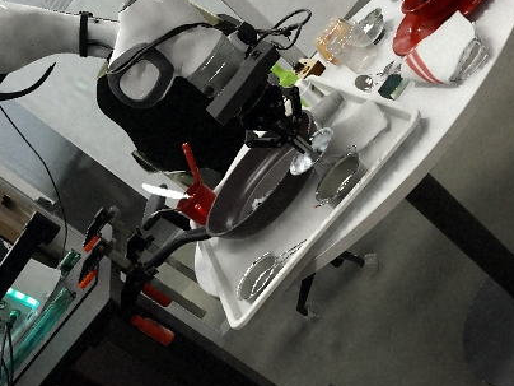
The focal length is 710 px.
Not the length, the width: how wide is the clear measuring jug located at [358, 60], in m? Something like 0.07 m.
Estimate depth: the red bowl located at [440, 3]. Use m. I'd say 1.26 m.
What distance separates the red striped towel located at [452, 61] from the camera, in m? Its depth is about 1.09 m.
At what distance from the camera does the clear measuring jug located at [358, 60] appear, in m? Approximately 1.44 m.
